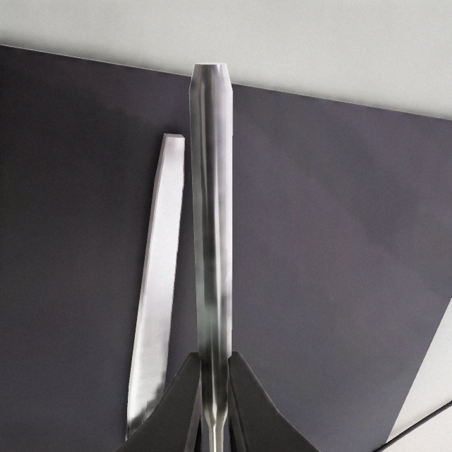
Relative to my fingers, the mouse cable at (x=424, y=420) is on my right.
Looking through the camera, the metal tweezers at (x=143, y=381) is about seven inches away.
Compared with the fingertips, the metal tweezers at (x=143, y=381) sits off to the side by one inch to the left.
The mouse cable at (x=424, y=420) lies ahead of the gripper tips, along the gripper axis, by four inches.
